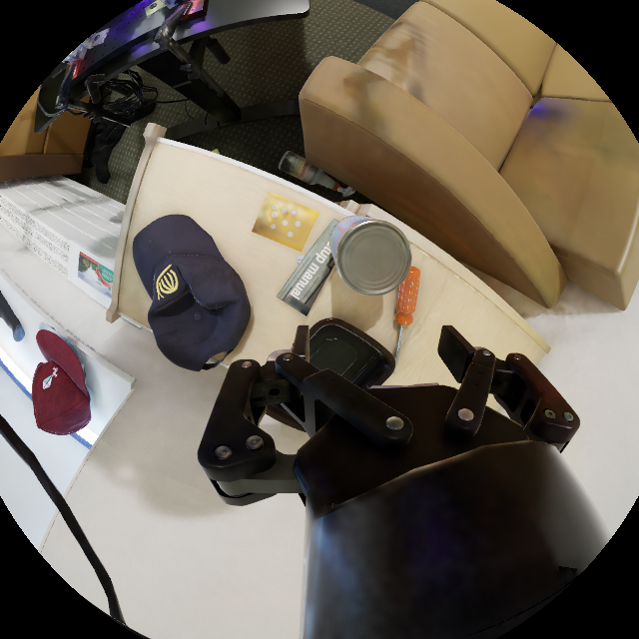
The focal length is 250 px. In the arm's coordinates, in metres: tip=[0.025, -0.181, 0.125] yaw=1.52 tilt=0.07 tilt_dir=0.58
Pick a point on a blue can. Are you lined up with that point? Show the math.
Blue can: pixel (361, 251)
Spot straight below the gripper: (357, 289)
Error right in the image ≈ 0.003 m
Error up in the image ≈ 0.037 m
Image right, in the arm's axes = (cos(yaw), sin(yaw)) = (cos(1.52), sin(1.52)) = (0.051, 0.999)
Image up, in the arm's axes = (-sin(yaw), cos(yaw)) = (-0.999, 0.051)
Move = error right * image right + error up * image up = 0.003 * (0.051, 0.999) + 0.037 * (-0.999, 0.051) = (-0.037, 0.005) m
Target = tip + move = (0.025, -0.181) + (-0.037, 0.005) = (-0.012, -0.176) m
Distance to move = sqrt((-0.037)^2 + 0.005^2) = 0.037 m
Lined up (within 0.02 m)? 0.037 >= 0.02, so no
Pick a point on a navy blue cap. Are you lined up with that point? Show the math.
Navy blue cap: pixel (207, 306)
Spot straight below the gripper: (357, 289)
Error right in the image ≈ -0.206 m
Error up in the image ≈ -0.058 m
Image right, in the arm's axes = (cos(yaw), sin(yaw)) = (cos(1.52), sin(1.52)) = (0.051, 0.999)
Image up, in the arm's axes = (-sin(yaw), cos(yaw)) = (-0.999, 0.051)
Move = error right * image right + error up * image up = -0.206 * (0.051, 0.999) + (-0.058) * (-0.999, 0.051) = (0.047, -0.209) m
Target = tip + move = (0.025, -0.181) + (0.047, -0.209) = (0.072, -0.390) m
Distance to move = sqrt(0.047^2 + (-0.209)^2) = 0.214 m
Lined up (within 0.02 m)? 0.214 >= 0.02, so no
